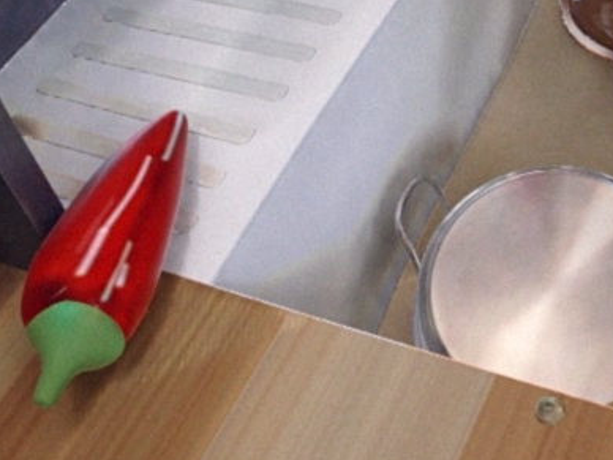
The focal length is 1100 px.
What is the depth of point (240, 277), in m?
0.317
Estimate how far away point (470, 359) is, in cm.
34.1
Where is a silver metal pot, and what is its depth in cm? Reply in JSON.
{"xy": [539, 285], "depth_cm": 35.1}
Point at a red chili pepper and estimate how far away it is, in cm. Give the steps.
Location: (103, 225)
Endpoints: (55, 225), (156, 287)
Apparent span = √((156 − 55)² + (287 − 225)²) = 119 px
Real span ≈ 3.0 cm
Distance = focal length × real span ÷ apparent span = 1100 × 3.0 ÷ 119 = 27.7 cm
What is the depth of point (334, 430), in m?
0.263
